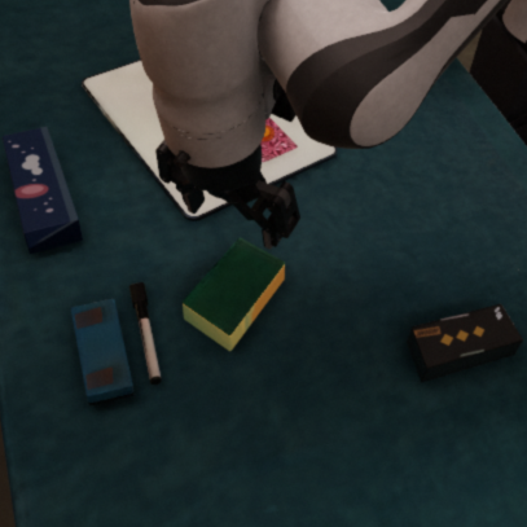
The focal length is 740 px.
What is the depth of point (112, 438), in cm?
69.1
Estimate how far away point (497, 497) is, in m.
0.690
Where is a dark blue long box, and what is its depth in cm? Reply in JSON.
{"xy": [39, 197], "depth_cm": 82.4}
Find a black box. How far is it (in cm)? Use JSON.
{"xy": [465, 348], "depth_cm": 75.4}
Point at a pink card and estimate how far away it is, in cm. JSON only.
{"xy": [276, 148], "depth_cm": 95.7}
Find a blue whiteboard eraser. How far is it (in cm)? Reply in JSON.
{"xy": [101, 374], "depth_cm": 70.7}
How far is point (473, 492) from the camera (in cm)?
69.1
